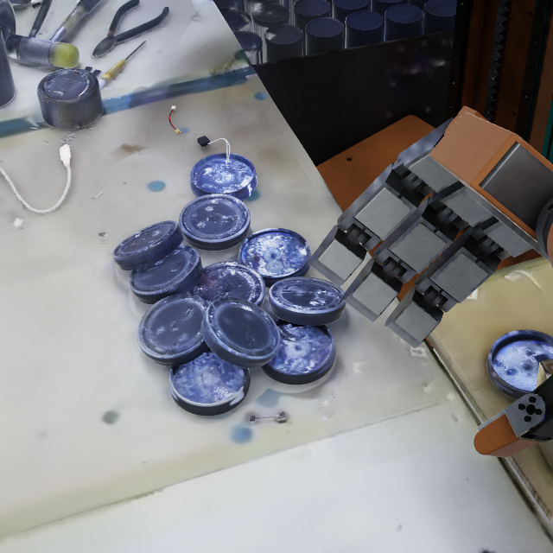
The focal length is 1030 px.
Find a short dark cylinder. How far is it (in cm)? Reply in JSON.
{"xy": [69, 105], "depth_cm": 104.2}
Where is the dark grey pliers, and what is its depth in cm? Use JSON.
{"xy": [102, 49], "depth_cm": 115.9}
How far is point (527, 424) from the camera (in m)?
0.621
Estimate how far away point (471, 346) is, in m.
0.829
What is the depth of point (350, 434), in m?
0.780
